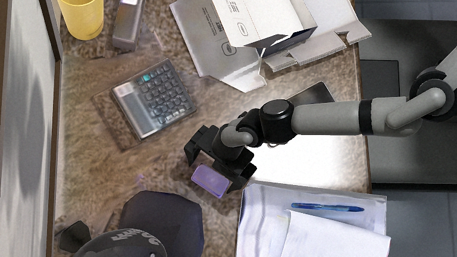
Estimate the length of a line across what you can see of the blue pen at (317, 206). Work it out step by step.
Actual size ≈ 14.8 cm
Opposite edges: (291, 205), (364, 209)
Size in pixels = sqrt((364 - 291)^2 + (209 - 205)^2) = 73 px
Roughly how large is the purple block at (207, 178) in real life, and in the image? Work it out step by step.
Actual size ≈ 7.2 cm
Opposite edges: (195, 170), (225, 190)
Size in pixels = sqrt((225 - 195)^2 + (190 - 170)^2) = 36 px
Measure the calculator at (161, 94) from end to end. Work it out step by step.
Actual size ≈ 13.7 cm
Opposite edges: (125, 115), (182, 83)
Size in pixels = sqrt((182 - 125)^2 + (115 - 83)^2) = 65 px
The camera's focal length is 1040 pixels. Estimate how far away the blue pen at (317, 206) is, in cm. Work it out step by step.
Distance = focal length * actual size / size in pixels = 1040 * 14.8 / 73 = 210.8 cm
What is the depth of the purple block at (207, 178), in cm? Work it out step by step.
Distance = focal length * actual size / size in pixels = 1040 * 7.2 / 36 = 208.0 cm
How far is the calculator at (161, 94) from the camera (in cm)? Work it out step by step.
Distance = focal length * actual size / size in pixels = 1040 * 13.7 / 65 = 219.2 cm
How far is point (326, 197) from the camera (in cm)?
207.5
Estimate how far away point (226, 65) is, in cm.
214.5
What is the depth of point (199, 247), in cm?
202.4
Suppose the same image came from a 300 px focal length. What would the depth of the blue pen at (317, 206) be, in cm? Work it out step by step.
Distance = focal length * actual size / size in pixels = 300 * 14.8 / 73 = 60.8 cm
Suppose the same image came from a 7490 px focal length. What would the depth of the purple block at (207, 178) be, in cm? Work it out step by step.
Distance = focal length * actual size / size in pixels = 7490 * 7.2 / 36 = 1498.0 cm
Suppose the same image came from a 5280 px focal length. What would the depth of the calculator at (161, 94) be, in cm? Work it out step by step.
Distance = focal length * actual size / size in pixels = 5280 * 13.7 / 65 = 1112.9 cm
